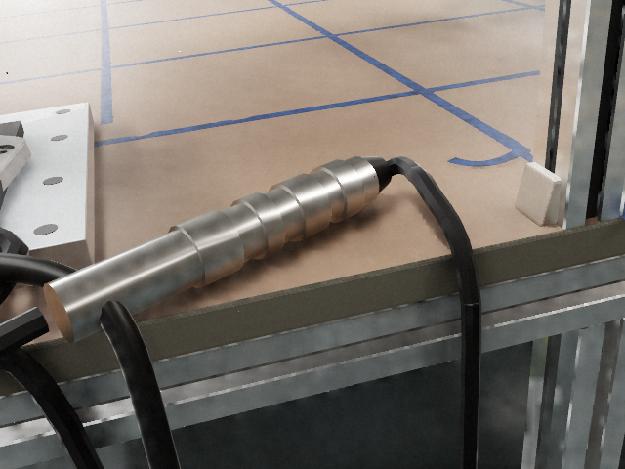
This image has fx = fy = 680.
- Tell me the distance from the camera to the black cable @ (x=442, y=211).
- 29.7 centimeters
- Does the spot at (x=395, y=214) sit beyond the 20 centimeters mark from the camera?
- Yes
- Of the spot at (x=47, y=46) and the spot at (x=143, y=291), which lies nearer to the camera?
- The spot at (x=143, y=291)
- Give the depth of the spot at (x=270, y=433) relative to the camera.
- 127.3 centimeters
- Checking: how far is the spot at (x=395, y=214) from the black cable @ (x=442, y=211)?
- 5.0 centimeters
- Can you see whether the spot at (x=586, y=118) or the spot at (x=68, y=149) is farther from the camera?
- The spot at (x=68, y=149)
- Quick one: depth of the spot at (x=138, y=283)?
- 26.1 centimeters
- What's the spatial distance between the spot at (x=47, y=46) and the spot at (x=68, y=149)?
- 47.2 centimeters
